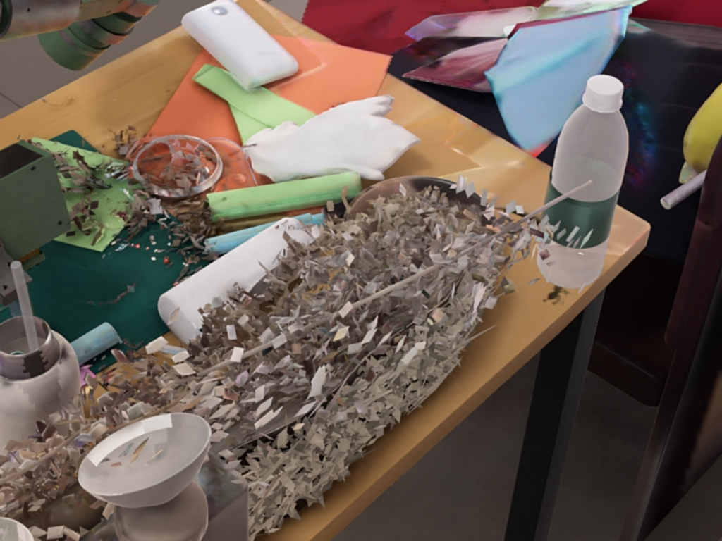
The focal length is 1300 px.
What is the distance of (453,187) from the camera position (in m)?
1.07

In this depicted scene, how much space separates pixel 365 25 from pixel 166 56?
0.74 m

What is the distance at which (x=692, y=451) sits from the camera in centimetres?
184.0

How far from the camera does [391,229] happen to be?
3.871 feet

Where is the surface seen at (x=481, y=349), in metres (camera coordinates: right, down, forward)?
(0.106, 0.069, 1.136)

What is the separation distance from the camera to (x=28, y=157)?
1.02 metres

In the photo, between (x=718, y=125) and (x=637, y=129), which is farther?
(x=637, y=129)

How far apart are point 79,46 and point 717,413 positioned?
3.504 ft

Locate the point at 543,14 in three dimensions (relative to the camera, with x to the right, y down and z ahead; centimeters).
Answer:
(27.4, -38.5, 195.3)

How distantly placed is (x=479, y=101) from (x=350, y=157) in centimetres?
41.3

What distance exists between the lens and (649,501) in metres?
1.79

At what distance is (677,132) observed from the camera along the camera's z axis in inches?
64.68

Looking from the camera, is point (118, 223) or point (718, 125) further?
point (718, 125)

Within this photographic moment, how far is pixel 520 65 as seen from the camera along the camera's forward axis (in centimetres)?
153.7

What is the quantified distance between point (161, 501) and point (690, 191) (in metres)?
0.88

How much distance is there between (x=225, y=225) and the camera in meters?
1.24

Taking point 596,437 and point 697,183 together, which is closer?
point 697,183
